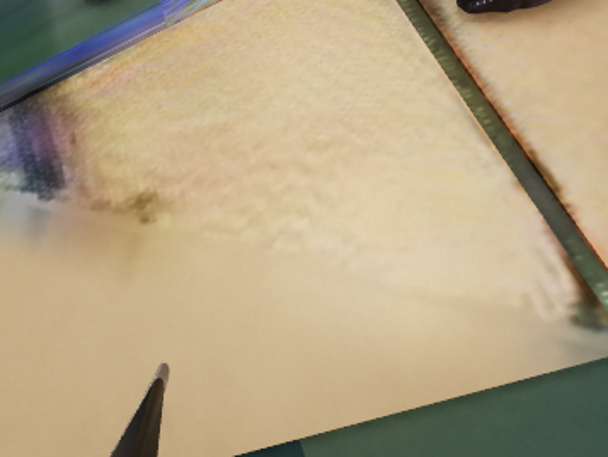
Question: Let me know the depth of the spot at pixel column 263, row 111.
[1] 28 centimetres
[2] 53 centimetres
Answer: [1] 28 centimetres

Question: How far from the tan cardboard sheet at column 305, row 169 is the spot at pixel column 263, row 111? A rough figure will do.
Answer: 6 centimetres

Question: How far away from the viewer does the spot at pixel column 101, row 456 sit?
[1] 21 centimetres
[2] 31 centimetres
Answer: [1] 21 centimetres

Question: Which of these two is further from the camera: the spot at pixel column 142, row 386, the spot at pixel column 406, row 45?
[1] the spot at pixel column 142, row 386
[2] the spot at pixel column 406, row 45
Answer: [2] the spot at pixel column 406, row 45

